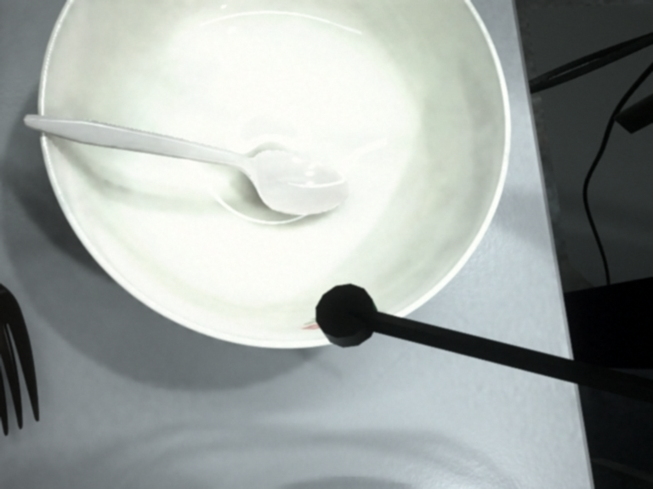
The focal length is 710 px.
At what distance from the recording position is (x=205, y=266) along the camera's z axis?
0.302 meters

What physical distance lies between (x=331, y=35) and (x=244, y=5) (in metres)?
0.042

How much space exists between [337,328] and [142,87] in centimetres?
22.9

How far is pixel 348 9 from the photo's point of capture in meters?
0.321

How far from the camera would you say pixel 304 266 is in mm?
313

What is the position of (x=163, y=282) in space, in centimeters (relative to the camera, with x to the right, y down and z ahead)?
(-6.4, 1.5, 27.8)

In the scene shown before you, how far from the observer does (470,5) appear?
0.282 meters

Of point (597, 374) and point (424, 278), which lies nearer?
point (597, 374)

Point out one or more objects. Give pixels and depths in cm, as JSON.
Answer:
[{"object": "black plastic fork", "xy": [7, 302], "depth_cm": 27.3}, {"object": "white plastic spoon", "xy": [298, 175], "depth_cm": 32.4}]

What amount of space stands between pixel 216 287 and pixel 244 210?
0.139 feet

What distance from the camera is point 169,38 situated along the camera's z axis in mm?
310

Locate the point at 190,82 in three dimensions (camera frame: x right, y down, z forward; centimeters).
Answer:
(-6.2, -7.3, 32.0)

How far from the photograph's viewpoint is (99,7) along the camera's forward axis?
0.271 m

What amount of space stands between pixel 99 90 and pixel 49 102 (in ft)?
0.132

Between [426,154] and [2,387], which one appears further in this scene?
[426,154]

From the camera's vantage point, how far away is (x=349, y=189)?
1.079 ft

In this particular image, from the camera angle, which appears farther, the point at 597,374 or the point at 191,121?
the point at 191,121

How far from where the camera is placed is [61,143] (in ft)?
0.845
